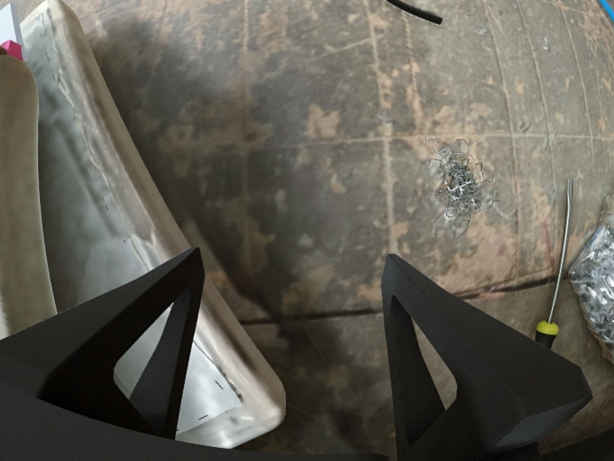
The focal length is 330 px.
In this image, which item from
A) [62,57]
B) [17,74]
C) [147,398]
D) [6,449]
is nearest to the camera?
[6,449]

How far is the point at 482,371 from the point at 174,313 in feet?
0.291

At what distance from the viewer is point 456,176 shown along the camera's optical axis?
0.835 ft

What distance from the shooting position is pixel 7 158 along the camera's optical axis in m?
0.128

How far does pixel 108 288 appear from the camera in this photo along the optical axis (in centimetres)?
19.8

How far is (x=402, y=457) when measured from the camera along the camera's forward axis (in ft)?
0.257

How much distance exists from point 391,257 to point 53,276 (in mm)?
244

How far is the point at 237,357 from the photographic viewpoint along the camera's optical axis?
20.5cm

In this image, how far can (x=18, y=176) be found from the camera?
13.8 cm

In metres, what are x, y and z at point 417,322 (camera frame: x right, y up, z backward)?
(0.029, -0.024, -0.079)

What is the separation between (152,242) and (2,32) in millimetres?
220

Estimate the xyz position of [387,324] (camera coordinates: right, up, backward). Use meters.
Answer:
(0.027, -0.031, -0.104)

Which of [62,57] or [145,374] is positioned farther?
[62,57]

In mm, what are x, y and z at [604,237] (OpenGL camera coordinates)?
(327, -11, -252)

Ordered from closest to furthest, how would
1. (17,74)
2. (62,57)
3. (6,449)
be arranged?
(6,449) < (17,74) < (62,57)

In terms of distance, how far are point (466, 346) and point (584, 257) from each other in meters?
0.341

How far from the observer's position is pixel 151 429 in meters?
0.068

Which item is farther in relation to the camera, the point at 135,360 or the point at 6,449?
the point at 135,360

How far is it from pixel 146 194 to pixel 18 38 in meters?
0.166

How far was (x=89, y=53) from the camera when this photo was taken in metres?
0.207

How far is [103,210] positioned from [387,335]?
0.196m

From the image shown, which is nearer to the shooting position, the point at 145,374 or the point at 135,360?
the point at 145,374

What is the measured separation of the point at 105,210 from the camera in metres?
0.194
